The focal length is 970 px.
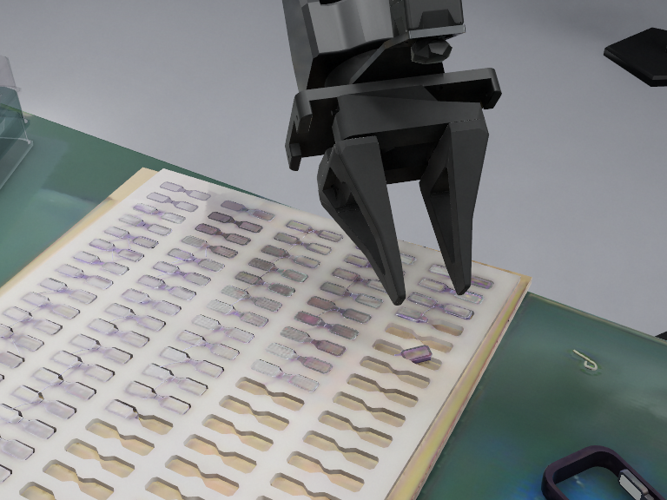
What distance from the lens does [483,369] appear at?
0.489 meters

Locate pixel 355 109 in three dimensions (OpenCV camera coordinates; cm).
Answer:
(1.0, -6.6, 45.6)

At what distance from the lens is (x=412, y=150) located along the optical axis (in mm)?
507

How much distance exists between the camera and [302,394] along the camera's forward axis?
18.40 inches

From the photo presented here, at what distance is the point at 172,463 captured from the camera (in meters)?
0.435

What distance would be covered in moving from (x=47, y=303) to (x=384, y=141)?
0.206 metres

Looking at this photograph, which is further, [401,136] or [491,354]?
[491,354]

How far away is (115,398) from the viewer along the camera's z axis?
1.523 ft

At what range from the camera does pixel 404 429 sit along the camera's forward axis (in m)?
0.449

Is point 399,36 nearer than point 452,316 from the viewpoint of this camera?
Yes

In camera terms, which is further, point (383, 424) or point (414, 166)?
point (414, 166)

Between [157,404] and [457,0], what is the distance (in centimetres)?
23.1

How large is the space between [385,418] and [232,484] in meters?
0.080

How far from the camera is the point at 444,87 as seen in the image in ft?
1.549

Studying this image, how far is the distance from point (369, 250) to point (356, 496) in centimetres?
12.3

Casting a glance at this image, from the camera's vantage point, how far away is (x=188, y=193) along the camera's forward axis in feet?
2.018

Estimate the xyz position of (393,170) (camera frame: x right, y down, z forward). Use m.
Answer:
(0.031, -0.041, 0.503)
